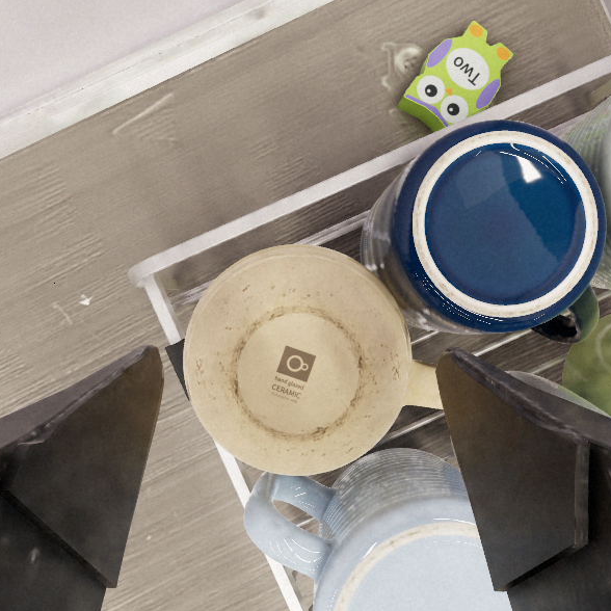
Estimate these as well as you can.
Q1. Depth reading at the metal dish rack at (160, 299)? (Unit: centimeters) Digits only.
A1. 23.4

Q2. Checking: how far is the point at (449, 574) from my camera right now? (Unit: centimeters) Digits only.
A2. 17.5

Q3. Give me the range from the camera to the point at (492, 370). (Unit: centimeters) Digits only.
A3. 11.9

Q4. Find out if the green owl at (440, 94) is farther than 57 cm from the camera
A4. no

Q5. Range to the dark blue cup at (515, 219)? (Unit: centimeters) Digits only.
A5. 17.5

